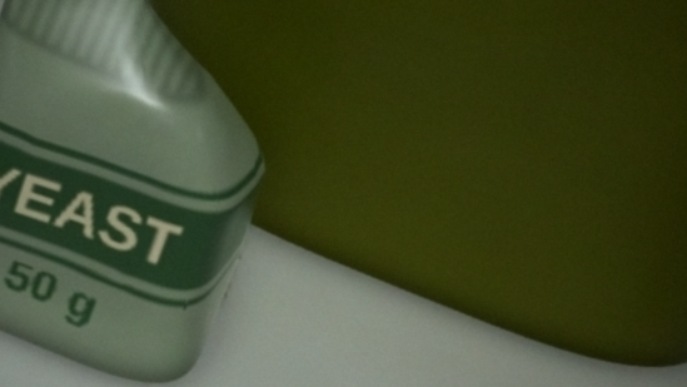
What's the distance from my viewpoint to pixel [94, 385]?

22.4 inches

Give me the range from the camera to the small pale green packet at pixel [70, 124].

21.8 inches

What's the distance between pixel [498, 330] and the small pale green packet at pixel [70, 124]?

4.0 inches

Give me the depth of pixel [234, 50].

23.7 inches

please estimate depth for pixel [53, 292]

22.4 inches

